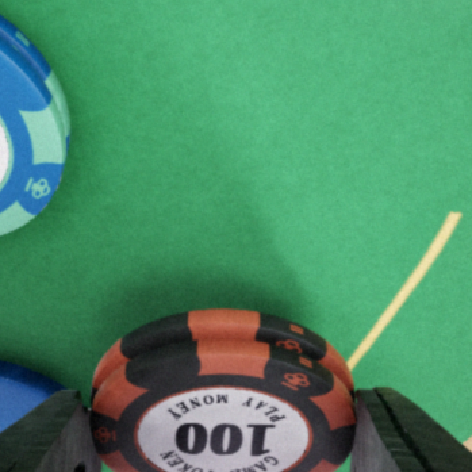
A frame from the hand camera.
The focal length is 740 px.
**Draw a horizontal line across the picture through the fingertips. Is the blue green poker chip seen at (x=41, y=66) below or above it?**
above

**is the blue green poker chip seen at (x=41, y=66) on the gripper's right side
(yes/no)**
no

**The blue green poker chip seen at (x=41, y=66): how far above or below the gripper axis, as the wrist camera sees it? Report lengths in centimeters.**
up by 5.3 centimetres

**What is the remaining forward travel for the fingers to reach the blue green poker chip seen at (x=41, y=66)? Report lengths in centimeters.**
0.6 centimetres

